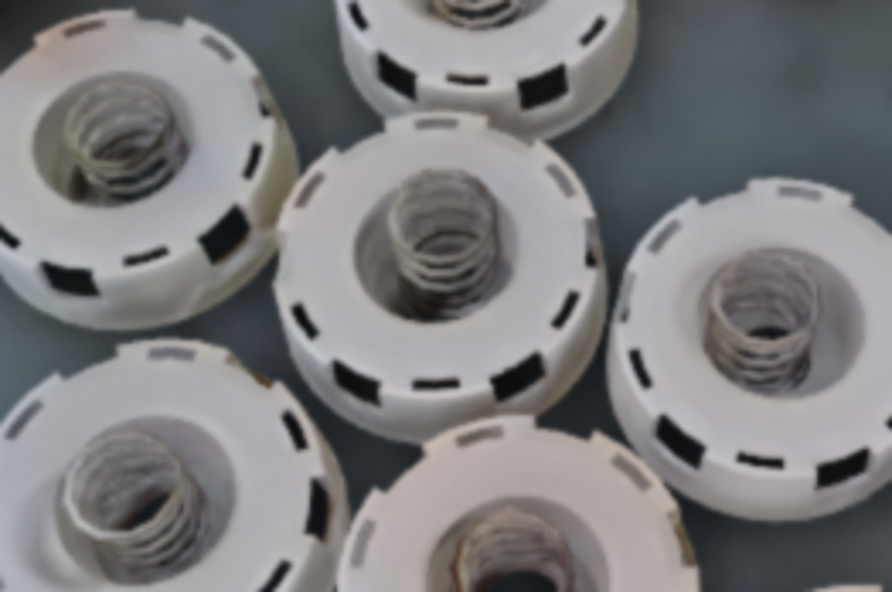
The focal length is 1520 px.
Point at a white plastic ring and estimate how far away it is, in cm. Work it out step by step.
Pixel: (59, 205)
Opposite edges: (55, 27), (198, 312)
Apparent size = √((198 - 55)² + (312 - 27)²) = 319 px
Real size ≈ 6.8 cm
Depth = focal length × real size / apparent size = 1520 × 6.8 / 319 = 32.4 cm
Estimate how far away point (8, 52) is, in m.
0.336
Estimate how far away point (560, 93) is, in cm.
33.4
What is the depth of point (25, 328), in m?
0.308
